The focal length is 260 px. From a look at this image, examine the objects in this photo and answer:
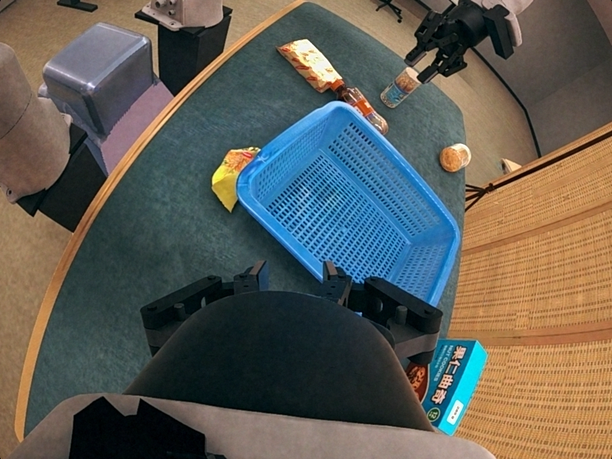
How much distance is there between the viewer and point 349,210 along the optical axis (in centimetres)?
48.3

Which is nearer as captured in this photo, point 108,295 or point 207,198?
point 108,295

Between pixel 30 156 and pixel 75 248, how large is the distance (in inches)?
6.22

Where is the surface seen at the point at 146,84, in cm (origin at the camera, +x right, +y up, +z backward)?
(-38.5, 34.9, -48.5)

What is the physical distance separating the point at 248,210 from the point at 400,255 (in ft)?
1.094

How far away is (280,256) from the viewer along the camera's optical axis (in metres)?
0.413

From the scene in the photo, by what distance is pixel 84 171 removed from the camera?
0.355 m

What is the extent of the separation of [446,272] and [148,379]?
1.513ft

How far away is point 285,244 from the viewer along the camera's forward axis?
0.309 m

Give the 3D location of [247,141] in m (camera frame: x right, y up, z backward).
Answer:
(-0.103, 0.155, -0.442)

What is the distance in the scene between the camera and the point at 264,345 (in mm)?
40

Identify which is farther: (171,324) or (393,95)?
(393,95)

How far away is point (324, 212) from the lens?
0.460 meters

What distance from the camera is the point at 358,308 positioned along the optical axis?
0.145 meters

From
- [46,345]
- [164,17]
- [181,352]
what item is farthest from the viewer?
[164,17]

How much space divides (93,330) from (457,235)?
2.063ft

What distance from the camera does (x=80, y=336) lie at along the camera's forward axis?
259 millimetres
